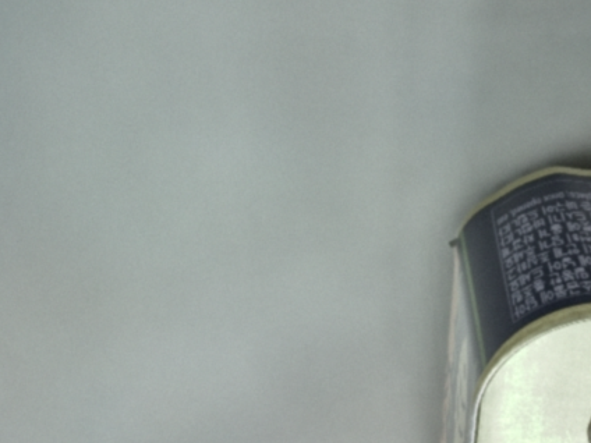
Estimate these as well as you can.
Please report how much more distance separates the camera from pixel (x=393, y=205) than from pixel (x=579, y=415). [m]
0.037 meters
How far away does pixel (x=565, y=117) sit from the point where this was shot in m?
0.186 meters
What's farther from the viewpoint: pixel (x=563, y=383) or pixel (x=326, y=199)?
pixel (x=326, y=199)
